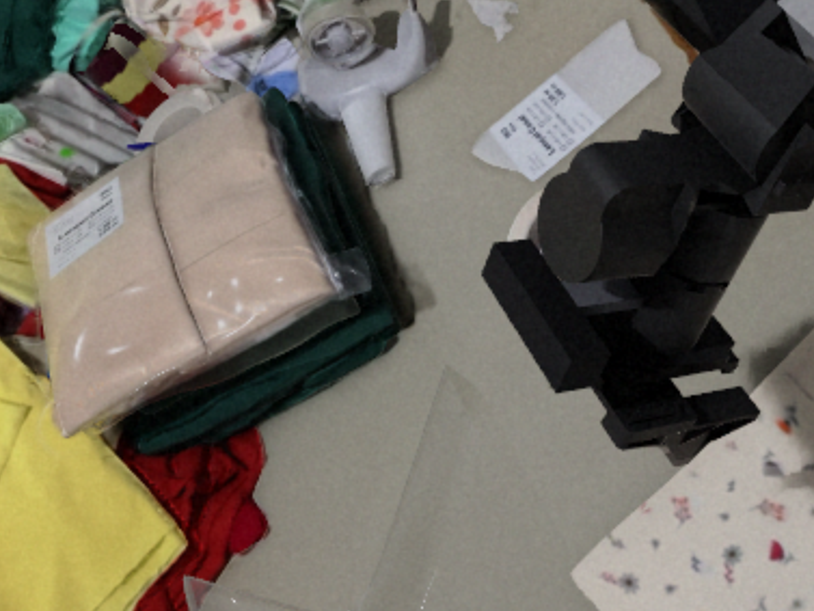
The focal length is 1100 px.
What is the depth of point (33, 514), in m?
1.027
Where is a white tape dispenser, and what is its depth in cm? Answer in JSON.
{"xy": [348, 93], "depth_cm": 128.7}
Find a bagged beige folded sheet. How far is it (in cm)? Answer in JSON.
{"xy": [171, 262], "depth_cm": 104.1}
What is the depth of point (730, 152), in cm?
55.4
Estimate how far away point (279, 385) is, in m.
1.092
